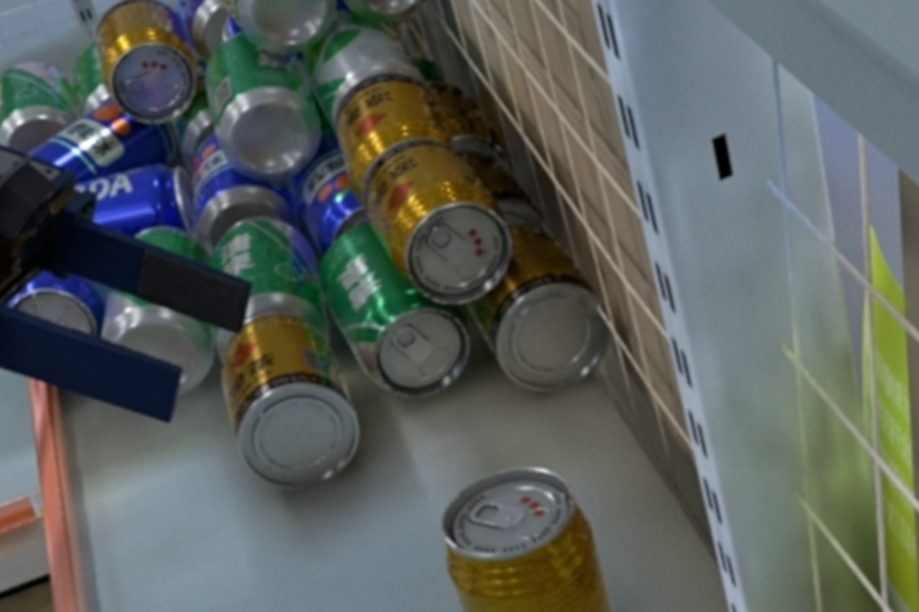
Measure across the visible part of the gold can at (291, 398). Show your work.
Physical size ≈ 6.4 cm
Opposite edges: (229, 414), (345, 385)
Size in the image = √((345 - 229)² + (414 - 385)²) = 120 px
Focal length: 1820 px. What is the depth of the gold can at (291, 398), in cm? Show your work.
Depth = focal length × physical size / size in the image = 1820 × 6.4 / 120 = 97.1 cm
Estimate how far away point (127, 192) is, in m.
1.200
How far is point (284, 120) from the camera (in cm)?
115.2
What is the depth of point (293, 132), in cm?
115.7
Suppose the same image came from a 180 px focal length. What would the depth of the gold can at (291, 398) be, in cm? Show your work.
Depth = focal length × physical size / size in the image = 180 × 6.4 / 120 = 9.6 cm
